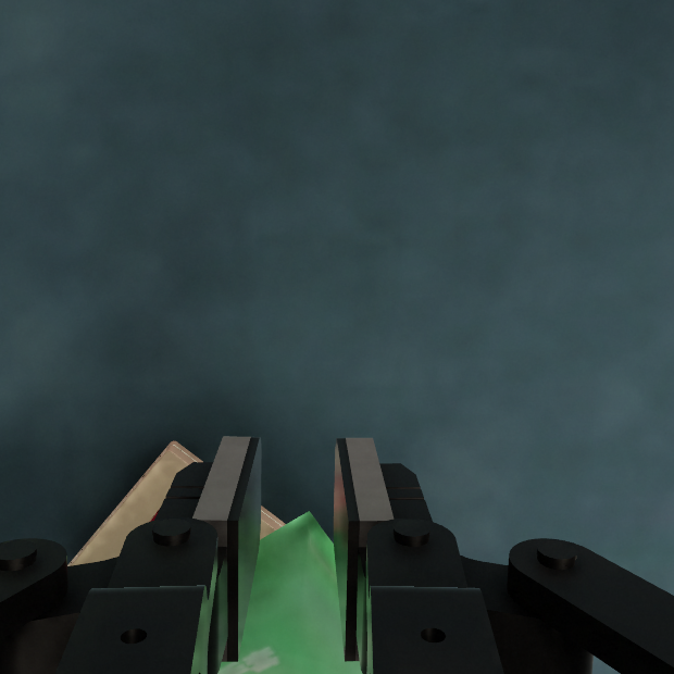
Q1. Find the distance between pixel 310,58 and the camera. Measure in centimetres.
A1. 19.8 cm.

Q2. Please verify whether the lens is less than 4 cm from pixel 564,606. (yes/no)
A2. No.

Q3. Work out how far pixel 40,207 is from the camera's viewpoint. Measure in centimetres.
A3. 20.5 cm.

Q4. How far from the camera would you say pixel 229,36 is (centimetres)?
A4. 19.6 cm.

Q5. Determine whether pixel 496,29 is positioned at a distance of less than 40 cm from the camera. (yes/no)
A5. Yes.

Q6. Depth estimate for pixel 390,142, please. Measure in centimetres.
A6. 20.3 cm.

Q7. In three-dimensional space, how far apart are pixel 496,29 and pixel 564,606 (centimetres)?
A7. 14.4 cm.

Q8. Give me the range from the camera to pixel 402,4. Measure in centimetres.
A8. 19.5 cm.

